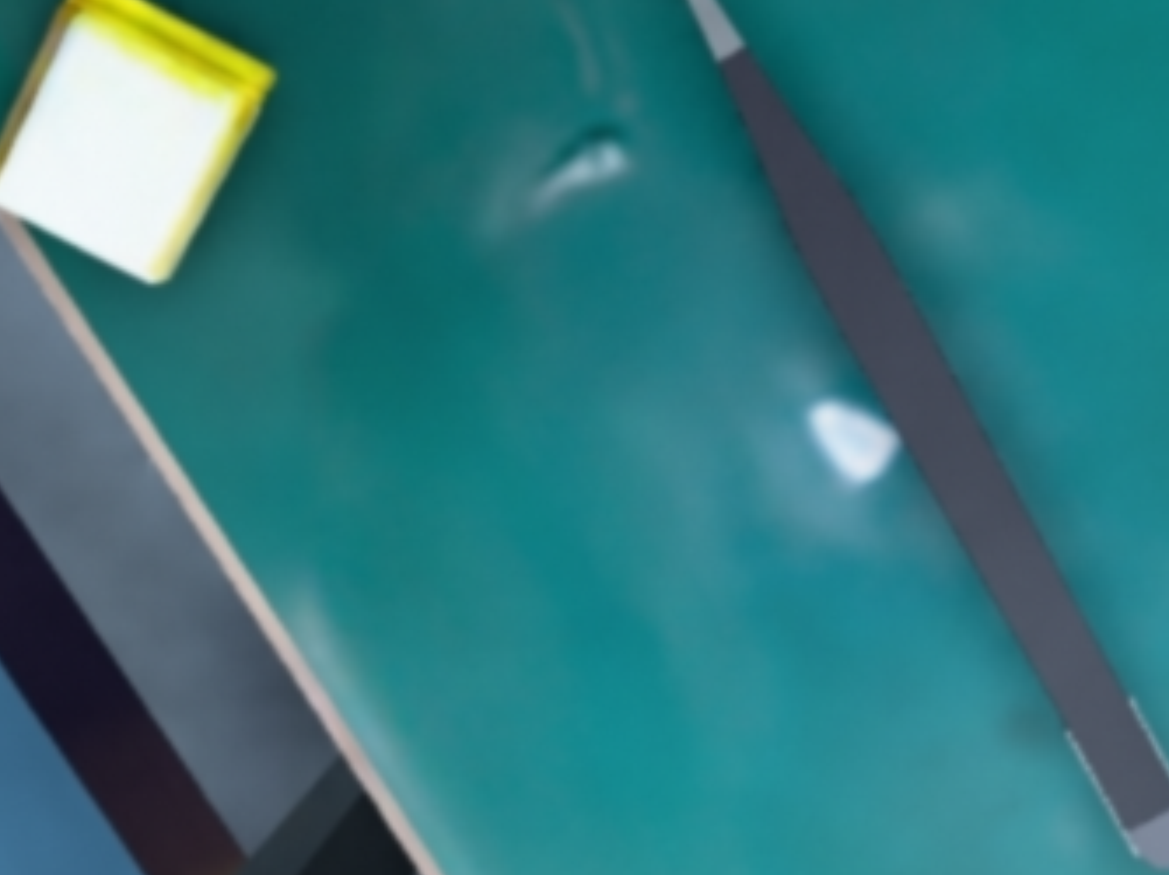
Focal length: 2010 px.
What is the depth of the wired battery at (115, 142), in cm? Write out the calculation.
Real size ≈ 2.8 cm
Edges: (64, 240), (179, 21)
Apparent size = √((179 - 64)² + (240 - 21)²) = 247 px
Distance = focal length · real size / apparent size = 2010 · 2.8 / 247 = 22.8 cm
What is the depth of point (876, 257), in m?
0.232
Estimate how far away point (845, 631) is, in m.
0.249
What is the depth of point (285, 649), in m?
0.252
